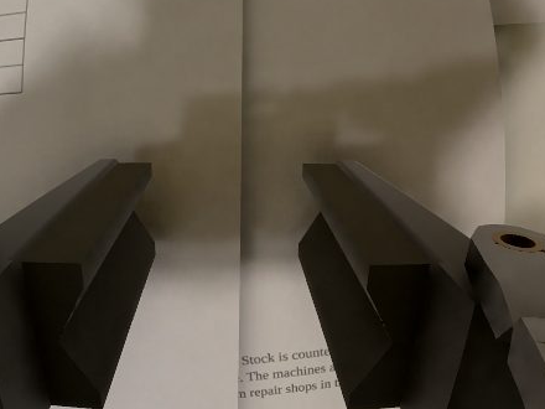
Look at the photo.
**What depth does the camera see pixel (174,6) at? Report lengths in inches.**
~4.4 inches

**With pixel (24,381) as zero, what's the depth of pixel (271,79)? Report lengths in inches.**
~2.7 inches

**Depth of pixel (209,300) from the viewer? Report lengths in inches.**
~4.7 inches

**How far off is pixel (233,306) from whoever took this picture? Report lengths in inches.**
~4.8 inches

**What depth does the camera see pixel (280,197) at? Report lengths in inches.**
~4.8 inches

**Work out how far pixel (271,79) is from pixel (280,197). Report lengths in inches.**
~1.1 inches

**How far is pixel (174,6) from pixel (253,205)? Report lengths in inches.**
~2.1 inches

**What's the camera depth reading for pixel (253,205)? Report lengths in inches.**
~4.8 inches

